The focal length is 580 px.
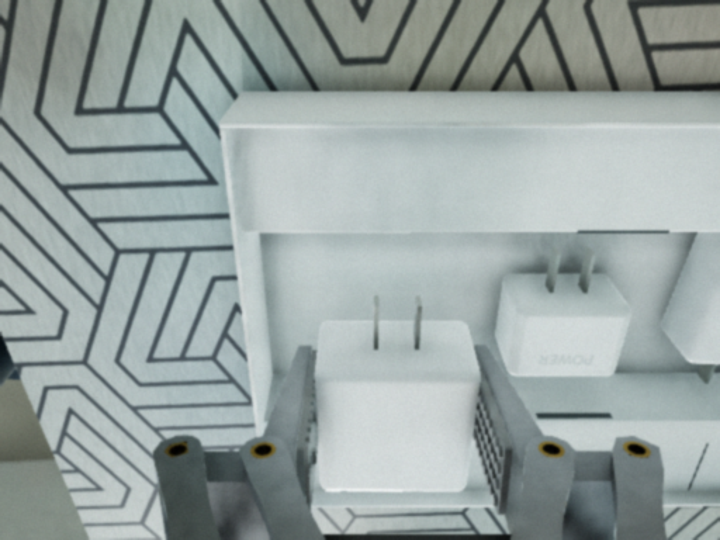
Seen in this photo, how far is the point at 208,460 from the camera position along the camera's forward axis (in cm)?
14.0

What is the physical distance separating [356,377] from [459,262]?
7.9 cm

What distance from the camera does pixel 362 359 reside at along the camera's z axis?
0.571ft

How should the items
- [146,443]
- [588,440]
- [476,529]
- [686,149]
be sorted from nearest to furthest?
1. [686,149]
2. [588,440]
3. [146,443]
4. [476,529]

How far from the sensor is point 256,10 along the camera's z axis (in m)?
0.18

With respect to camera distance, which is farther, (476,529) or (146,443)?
(476,529)

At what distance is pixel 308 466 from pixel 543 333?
105 millimetres

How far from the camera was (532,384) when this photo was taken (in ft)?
0.82

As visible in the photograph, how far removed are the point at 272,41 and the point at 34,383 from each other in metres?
0.19

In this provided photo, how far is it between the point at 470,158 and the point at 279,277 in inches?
3.67

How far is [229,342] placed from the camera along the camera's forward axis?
250 mm

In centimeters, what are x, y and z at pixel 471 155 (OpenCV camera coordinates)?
(3.4, -3.5, 17.6)

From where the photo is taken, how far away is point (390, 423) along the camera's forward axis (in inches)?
7.00

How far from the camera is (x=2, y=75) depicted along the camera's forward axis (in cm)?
19.5

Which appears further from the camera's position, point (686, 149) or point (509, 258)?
point (509, 258)

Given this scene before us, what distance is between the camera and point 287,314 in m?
0.24

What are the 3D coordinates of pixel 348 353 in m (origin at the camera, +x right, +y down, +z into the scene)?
(-0.004, 0.025, 0.177)
